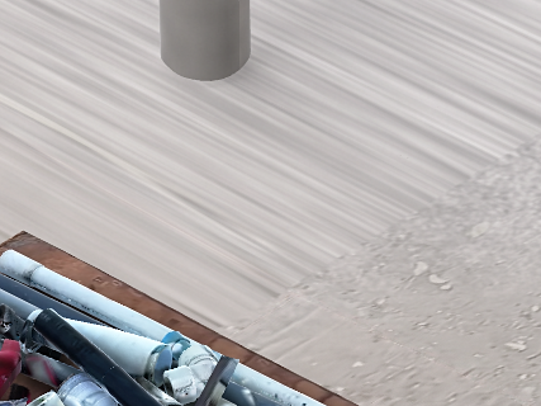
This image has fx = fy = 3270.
What depth would a depth sensor at the camera report for the black pipe at (x=120, y=382)?
(A) 8.6 feet
(B) 4.8 feet
A
camera to pixel (x=122, y=381) distance pls
(A) 81.9 feet
(B) 8.6 feet
(C) 18.2 feet
(D) 38.7 feet
B
Quick one: depth of pixel (x=50, y=373)?
(A) 8.8 feet
(B) 2.4 feet
(C) 4.6 feet
A
Where along the depth axis is pixel (x=119, y=288), counting from the camera?
(A) 9.3 feet
(B) 19.3 feet
A
Pixel (x=46, y=334) is less than 20 feet from camera, true?
(A) Yes
(B) No
A
